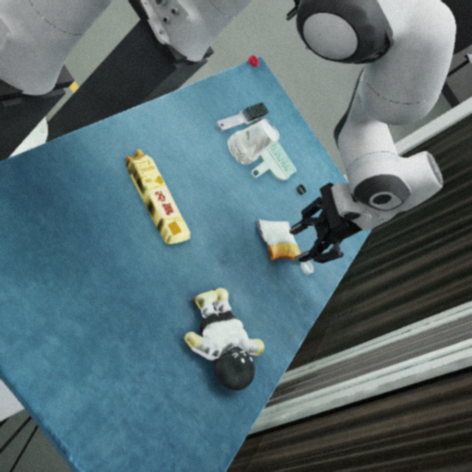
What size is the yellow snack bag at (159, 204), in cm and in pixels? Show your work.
Real size: about 18.4 cm
Edges: (135, 156), (179, 242)
Size in pixels = sqrt((179 - 135)^2 + (242 - 156)^2) = 97 px
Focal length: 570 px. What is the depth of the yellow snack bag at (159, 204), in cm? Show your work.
Distance = focal length * real size / size in pixels = 570 * 18.4 / 97 = 108.1 cm
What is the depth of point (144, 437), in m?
0.84
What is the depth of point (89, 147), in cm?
101.7
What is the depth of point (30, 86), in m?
0.94
